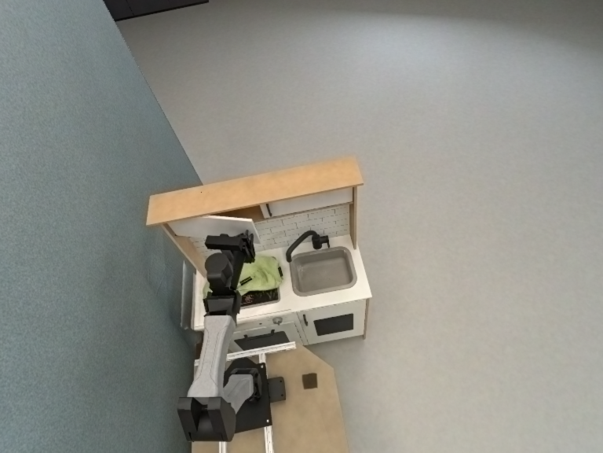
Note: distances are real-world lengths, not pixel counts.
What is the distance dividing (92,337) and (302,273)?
2.518ft

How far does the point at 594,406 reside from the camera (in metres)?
1.436

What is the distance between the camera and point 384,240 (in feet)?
6.524

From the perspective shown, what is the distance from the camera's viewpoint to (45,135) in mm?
821

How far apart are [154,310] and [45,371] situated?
489 millimetres

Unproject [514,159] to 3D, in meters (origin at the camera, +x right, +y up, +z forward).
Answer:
(1.340, 0.422, 2.196)

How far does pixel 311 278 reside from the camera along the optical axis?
1.397m

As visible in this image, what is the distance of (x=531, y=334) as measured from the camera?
1617mm

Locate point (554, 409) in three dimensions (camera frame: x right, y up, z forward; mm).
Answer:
(1049, -756, 1446)

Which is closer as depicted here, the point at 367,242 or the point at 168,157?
the point at 168,157

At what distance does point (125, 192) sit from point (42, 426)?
689mm

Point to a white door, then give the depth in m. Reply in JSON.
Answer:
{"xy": [340, 325], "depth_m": 1.457}

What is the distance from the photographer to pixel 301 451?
3.282 ft

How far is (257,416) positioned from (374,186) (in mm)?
1546

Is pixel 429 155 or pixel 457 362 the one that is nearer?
pixel 457 362

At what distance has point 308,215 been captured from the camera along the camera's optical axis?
1275 millimetres

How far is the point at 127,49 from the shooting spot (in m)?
1.369

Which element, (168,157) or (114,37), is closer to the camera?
(114,37)
